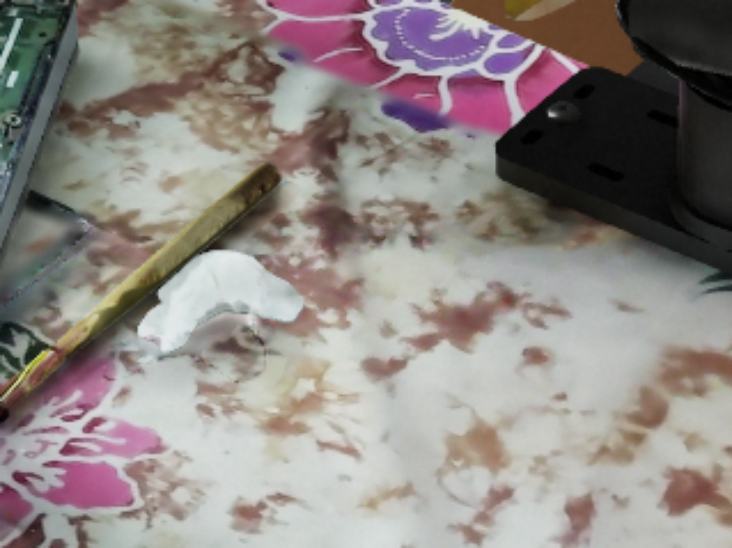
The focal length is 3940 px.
Query: From the camera's point of view, is the wooden handled paintbrush at [131, 287] more than 8 ft away? Format: JSON
Result: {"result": false}
Query: Compared with the spot at pixel [1, 3], is the spot at pixel [613, 19] closer to the camera? Format: JSON
Result: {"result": false}
Query: Depth estimate for the crumpled white tissue at [216, 274], please. Measure in feet. A rough figure will do. Format: JSON
Result: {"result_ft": 5}
Query: Camera-to-spot at pixel [730, 198] range? Measure in feet. A rough figure will do. Format: JSON
Result: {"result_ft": 5}
Query: What's the camera depth reading for the spot at pixel [49, 65]? Measure in feet. A rough figure will do. Format: JSON
Result: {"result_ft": 5}
